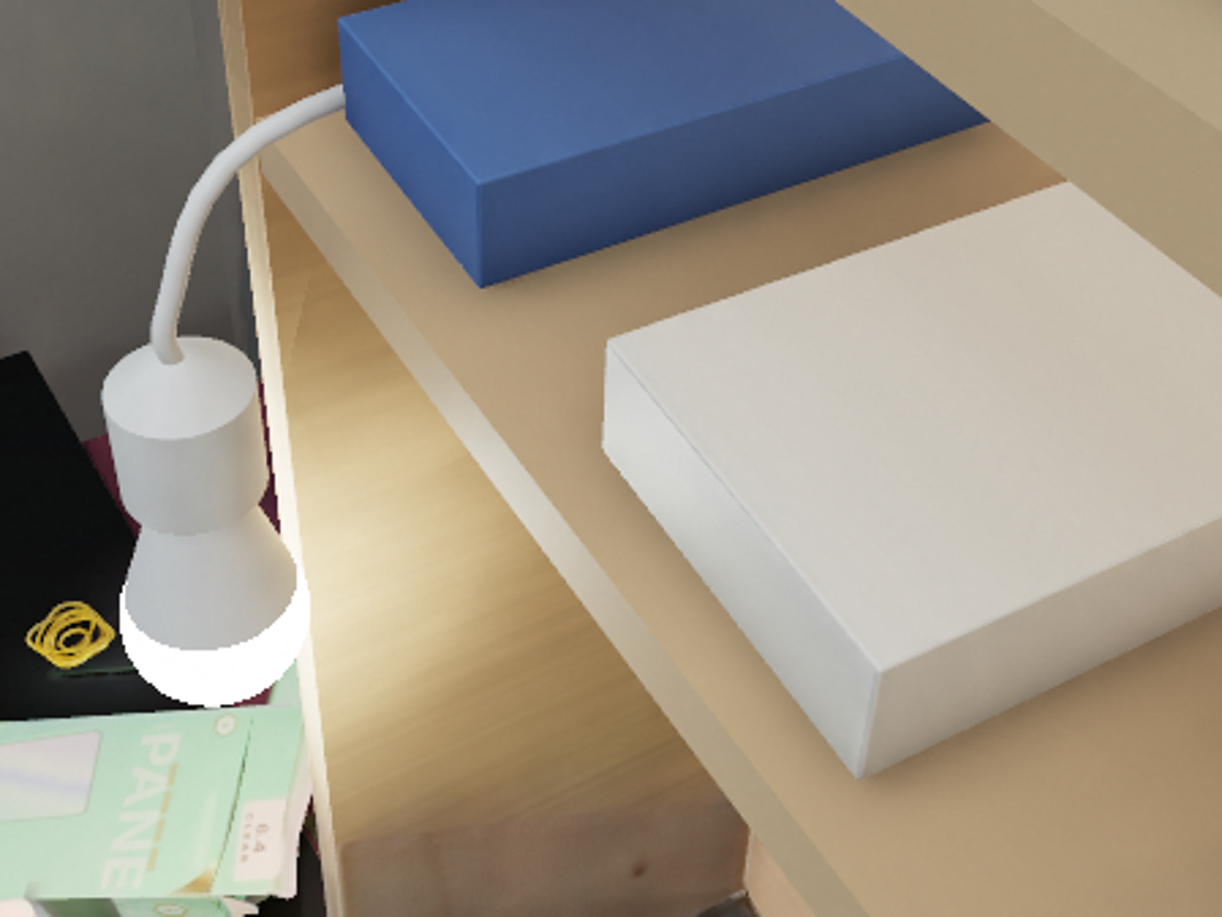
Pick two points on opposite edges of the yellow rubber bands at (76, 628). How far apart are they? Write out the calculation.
True size ≈ 3.5 cm
Edge pixels: (47, 658), (95, 610)
Apparent size = √((95 − 47)² + (658 − 610)²) = 68 px
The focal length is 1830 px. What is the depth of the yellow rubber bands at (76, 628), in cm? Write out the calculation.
Distance = focal length × true size ÷ apparent size = 1830 × 3.5 ÷ 68 = 94.2 cm
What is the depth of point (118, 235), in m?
1.790
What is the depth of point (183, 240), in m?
0.432
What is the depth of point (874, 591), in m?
0.294
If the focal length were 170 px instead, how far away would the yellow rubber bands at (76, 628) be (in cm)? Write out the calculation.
Distance = focal length × true size ÷ apparent size = 170 × 3.5 ÷ 68 = 8.8 cm
